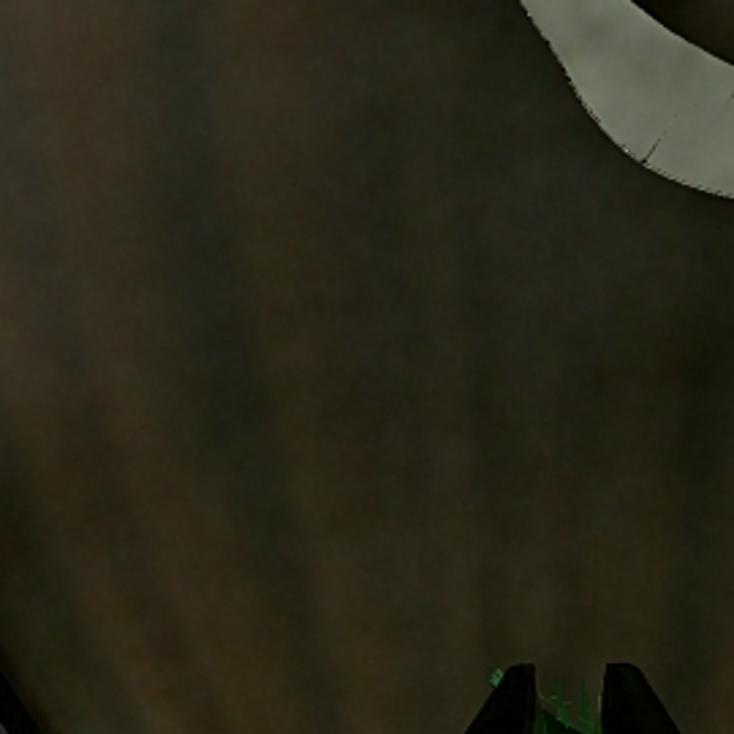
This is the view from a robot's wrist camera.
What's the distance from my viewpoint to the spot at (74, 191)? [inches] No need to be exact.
6 in.

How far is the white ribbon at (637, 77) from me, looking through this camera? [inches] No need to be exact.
4 in.

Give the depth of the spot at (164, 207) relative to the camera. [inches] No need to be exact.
6 in.

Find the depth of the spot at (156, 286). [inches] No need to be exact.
6 in.

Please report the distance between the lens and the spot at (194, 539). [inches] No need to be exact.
8 in.

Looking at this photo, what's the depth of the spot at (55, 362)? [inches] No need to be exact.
7 in.

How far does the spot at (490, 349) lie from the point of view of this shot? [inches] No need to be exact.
6 in.

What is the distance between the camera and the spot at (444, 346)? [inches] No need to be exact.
6 in.

